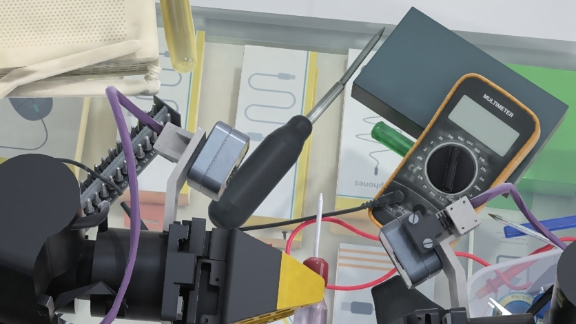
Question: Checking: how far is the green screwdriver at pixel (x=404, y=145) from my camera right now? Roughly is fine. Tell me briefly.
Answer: From the viewpoint of this photo, the green screwdriver at pixel (x=404, y=145) is 1.5m away.

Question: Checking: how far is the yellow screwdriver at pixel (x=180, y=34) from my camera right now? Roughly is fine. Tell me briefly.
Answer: From the viewpoint of this photo, the yellow screwdriver at pixel (x=180, y=34) is 1.5m away.

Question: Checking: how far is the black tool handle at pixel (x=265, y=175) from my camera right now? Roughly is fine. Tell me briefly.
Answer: From the viewpoint of this photo, the black tool handle at pixel (x=265, y=175) is 1.5m away.

